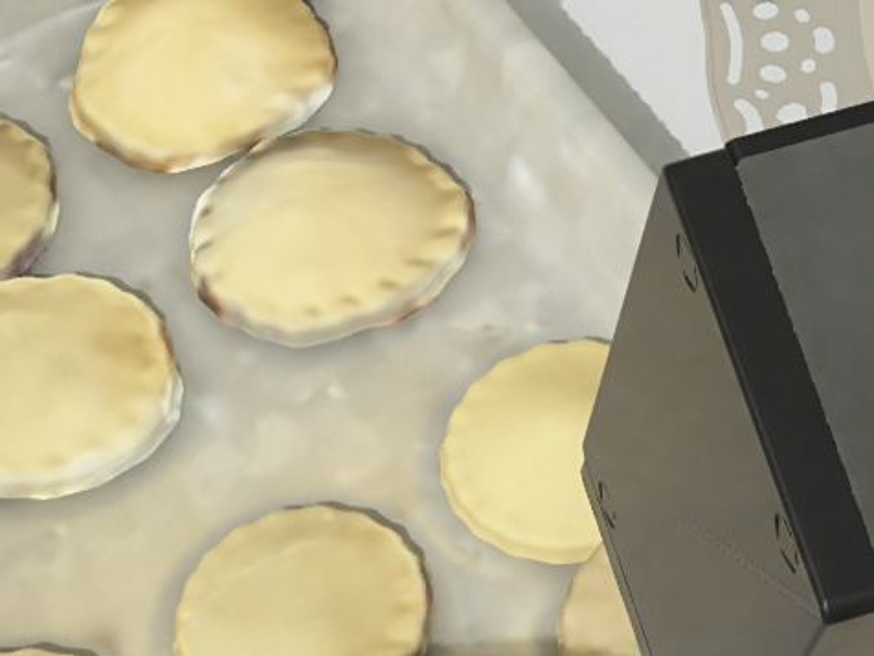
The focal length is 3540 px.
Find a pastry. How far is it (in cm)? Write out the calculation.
Location: (355, 234)
Edge pixels: (190, 267), (471, 197)
Apparent size = sqrt((471 - 190)^2 + (267 - 197)^2) = 290 px
True size ≈ 5.7 cm
Depth = focal length * true size / apparent size = 3540 * 5.7 / 290 = 69.6 cm
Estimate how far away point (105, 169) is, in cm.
72.5
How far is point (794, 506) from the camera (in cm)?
30.0
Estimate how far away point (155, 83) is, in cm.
72.5
